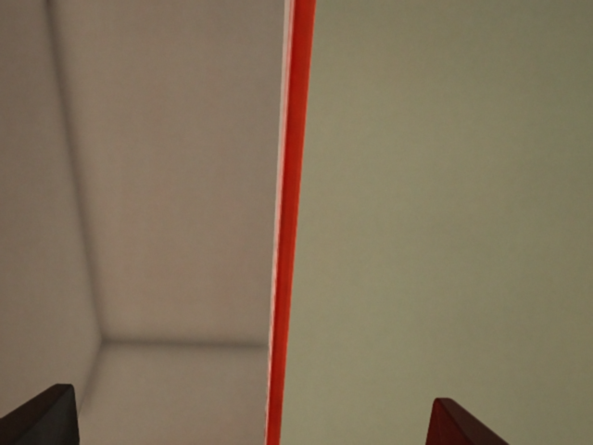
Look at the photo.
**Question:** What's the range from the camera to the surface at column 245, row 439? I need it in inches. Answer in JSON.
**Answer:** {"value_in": 14.9}

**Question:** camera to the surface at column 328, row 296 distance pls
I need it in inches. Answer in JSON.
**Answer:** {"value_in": 46.9}

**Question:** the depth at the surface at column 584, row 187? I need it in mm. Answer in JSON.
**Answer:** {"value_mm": 1242}

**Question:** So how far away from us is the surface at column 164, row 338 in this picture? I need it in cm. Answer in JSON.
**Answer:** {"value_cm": 43.4}

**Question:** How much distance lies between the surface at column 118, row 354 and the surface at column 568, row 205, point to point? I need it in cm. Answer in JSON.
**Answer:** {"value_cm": 102.4}

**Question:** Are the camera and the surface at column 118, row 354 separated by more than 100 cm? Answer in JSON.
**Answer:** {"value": false}

